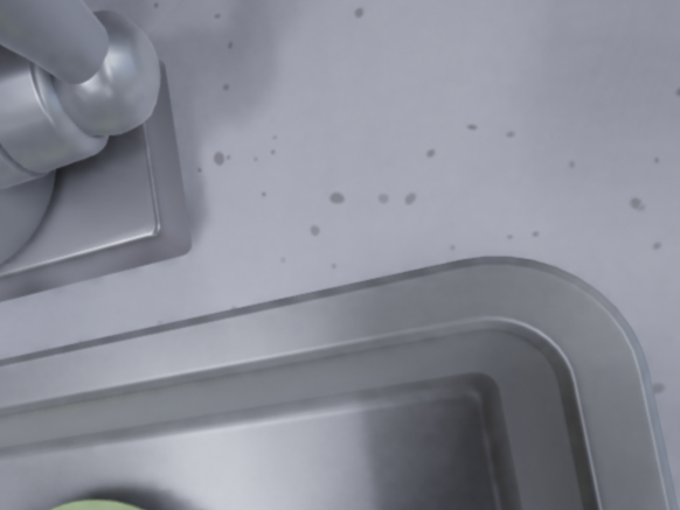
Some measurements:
1. what is distance of the spot at pixel (66, 473) to the camera
Roughly is fine.
About 21 centimetres.
2. Distance of the spot at pixel (49, 135) from the lens? Roughly is fine.
About 11 centimetres.
3. Would the spot at pixel (406, 328) be more than 20 centimetres from the camera in this shot? (yes/no)
No.
4. distance camera the spot at pixel (261, 269)
Roughly is fine.
About 15 centimetres.
5. Along the viewing direction, how far away is the spot at pixel (390, 110)? Roughly is fine.
About 15 centimetres.
6. please estimate depth for the spot at pixel (484, 396)
Roughly is fine.
About 19 centimetres.
7. Estimate the distance from the camera to the spot at pixel (584, 285). Roughly is fine.
About 13 centimetres.
